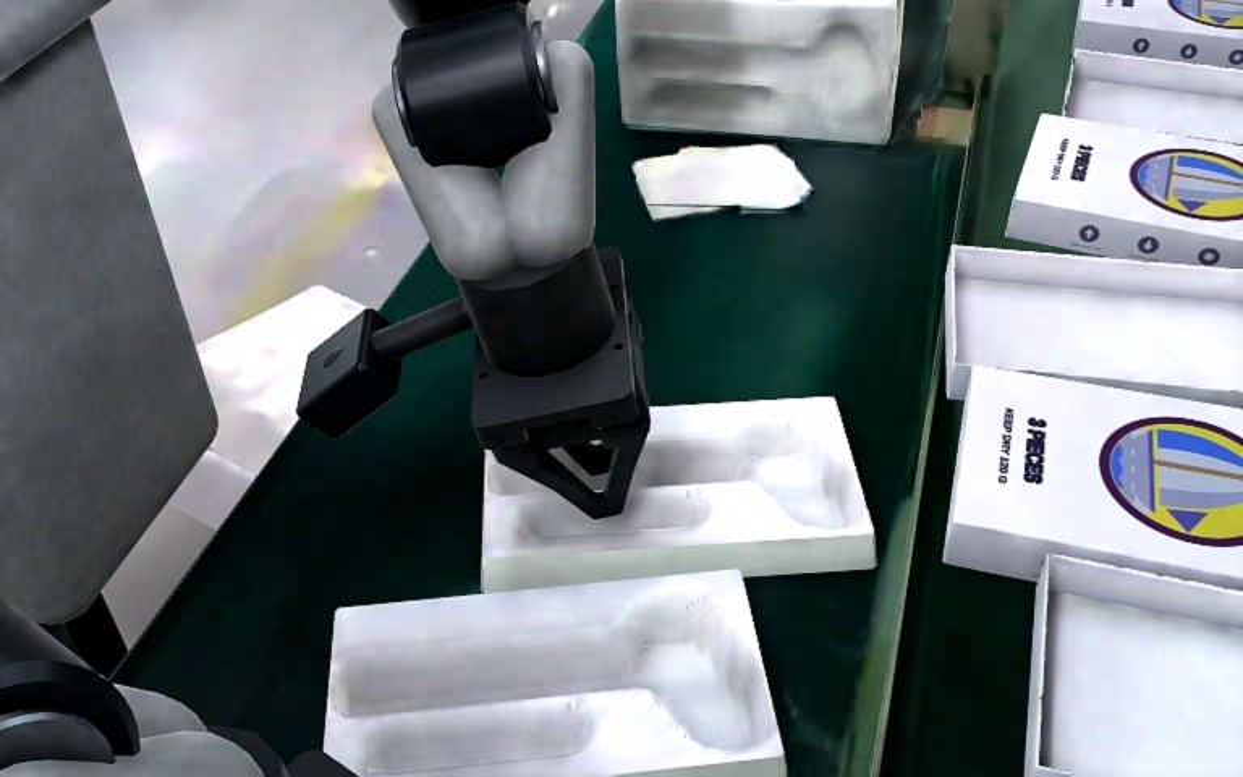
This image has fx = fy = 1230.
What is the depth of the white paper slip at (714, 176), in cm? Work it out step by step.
Real size ≈ 8.9 cm
Opposite edges: (663, 176), (797, 178)
Size in pixels = √((797 − 663)² + (178 − 176)²) = 134 px
Distance from the camera = focal length × real size / size in pixels = 1230 × 8.9 / 134 = 81.7 cm
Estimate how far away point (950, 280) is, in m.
0.672
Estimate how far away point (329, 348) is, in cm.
52.3
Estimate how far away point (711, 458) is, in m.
0.602
